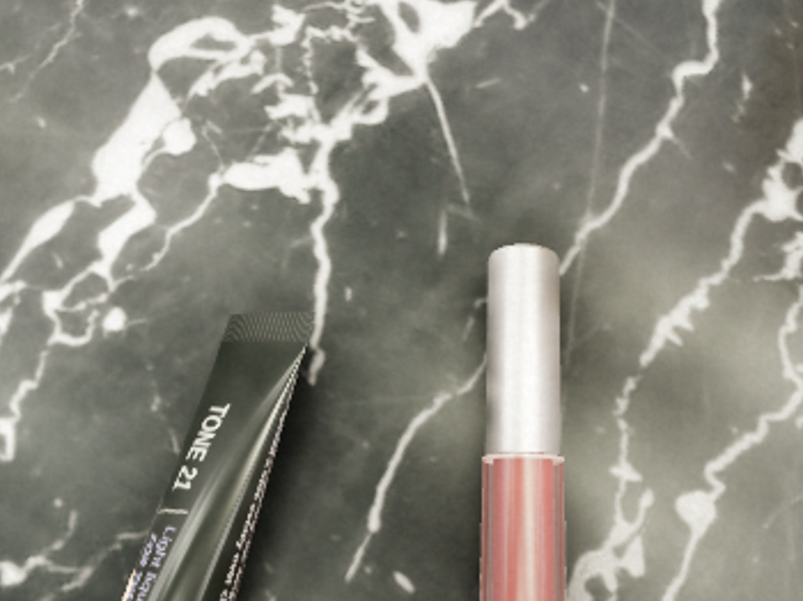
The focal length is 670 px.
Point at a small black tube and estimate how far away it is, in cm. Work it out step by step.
Pixel: (209, 544)
Edge pixels: (158, 505), (252, 536)
Apparent size = √((252 - 158)² + (536 - 505)²) = 99 px
True size ≈ 1.8 cm
Depth = focal length × true size / apparent size = 670 × 1.8 / 99 = 12.2 cm
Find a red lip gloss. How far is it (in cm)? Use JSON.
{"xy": [528, 512], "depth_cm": 11.5}
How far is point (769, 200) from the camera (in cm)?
14.6
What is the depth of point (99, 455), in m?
0.132
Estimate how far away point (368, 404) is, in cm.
13.5
